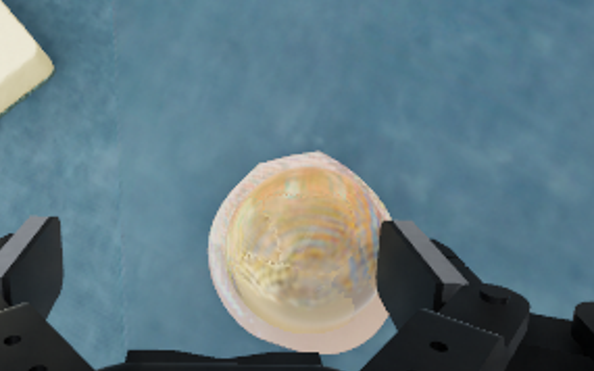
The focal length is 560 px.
Prompt: Please tell me the depth of the orange dome near (x=319, y=282) as seen from the camera. [millimeters] Return JSON.
Response: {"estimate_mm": 219}

Prompt: How far off is the spot at pixel (x=217, y=361) from whoever took this picture in millimeters? Return JSON.
Response: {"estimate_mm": 88}

Prompt: Depth of the spot at pixel (x=457, y=351) from the viewer in millimeters? Return JSON.
Response: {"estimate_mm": 85}

Prompt: Quick sanity check: the spot at pixel (x=261, y=230) more than 100 millimetres out from the camera? Return JSON.
Response: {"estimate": true}

Prompt: If I'm looking through this camera, how far away is the spot at pixel (x=317, y=184) in millimeters? Return JSON.
Response: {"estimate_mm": 229}

Prompt: Let me check the distance from the orange dome near (x=319, y=282) to the spot at pixel (x=453, y=334). [millimeters] Return JSON.
Response: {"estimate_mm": 131}

Prompt: What's the distance to the spot at pixel (x=349, y=221) from the camera position in millimeters? Return JSON.
Response: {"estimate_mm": 223}

Prompt: Let me know how far beyond the spot at pixel (x=453, y=334) the spot at pixel (x=303, y=215) sits along the viewing direction. [millimeters] Return JSON.
Response: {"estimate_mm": 130}

